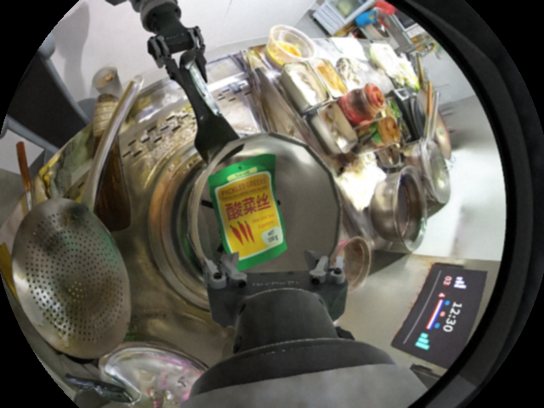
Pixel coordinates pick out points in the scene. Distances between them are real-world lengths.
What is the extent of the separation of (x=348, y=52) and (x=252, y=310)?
37.74 inches

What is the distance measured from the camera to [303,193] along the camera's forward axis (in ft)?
1.296

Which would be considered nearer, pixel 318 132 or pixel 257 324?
pixel 257 324

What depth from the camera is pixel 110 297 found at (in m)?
0.254

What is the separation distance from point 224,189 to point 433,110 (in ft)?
2.827

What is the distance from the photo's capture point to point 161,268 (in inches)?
12.92

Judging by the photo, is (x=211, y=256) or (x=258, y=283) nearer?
(x=258, y=283)

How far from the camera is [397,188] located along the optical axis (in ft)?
1.454

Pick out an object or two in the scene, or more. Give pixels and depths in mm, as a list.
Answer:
- steel strainer [111,342]: 199 mm

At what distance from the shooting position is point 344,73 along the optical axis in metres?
0.571

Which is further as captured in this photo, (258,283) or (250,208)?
(250,208)

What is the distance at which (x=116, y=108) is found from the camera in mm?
199

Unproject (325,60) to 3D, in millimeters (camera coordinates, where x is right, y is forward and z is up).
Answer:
(164, 469, 443)

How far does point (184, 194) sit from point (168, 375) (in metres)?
0.402

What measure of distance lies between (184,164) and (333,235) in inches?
12.09

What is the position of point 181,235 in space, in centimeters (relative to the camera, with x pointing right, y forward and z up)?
(-18.4, 36.0, -6.5)

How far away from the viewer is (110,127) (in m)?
0.203

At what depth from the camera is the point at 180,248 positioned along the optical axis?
0.332m
